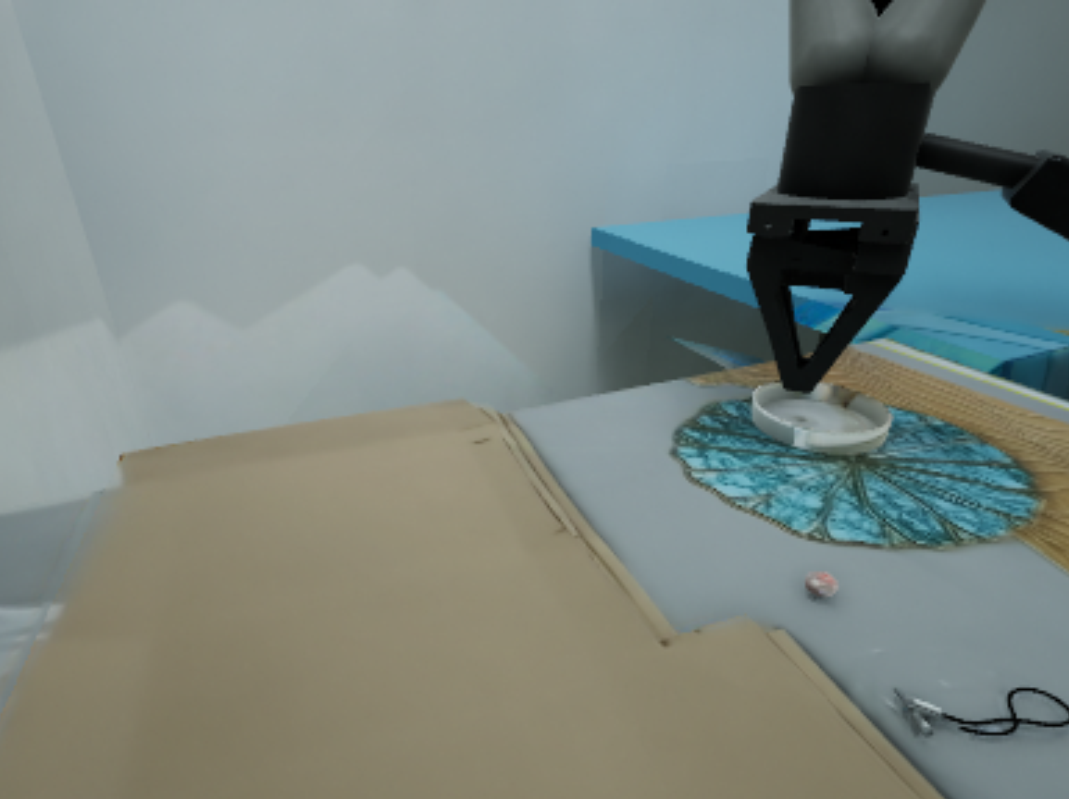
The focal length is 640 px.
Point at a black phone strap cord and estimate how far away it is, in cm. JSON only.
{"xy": [914, 711], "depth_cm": 18.9}
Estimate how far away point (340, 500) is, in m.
0.289
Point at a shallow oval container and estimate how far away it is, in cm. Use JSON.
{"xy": [823, 423], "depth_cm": 35.9}
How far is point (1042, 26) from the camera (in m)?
1.150
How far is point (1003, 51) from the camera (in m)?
1.141
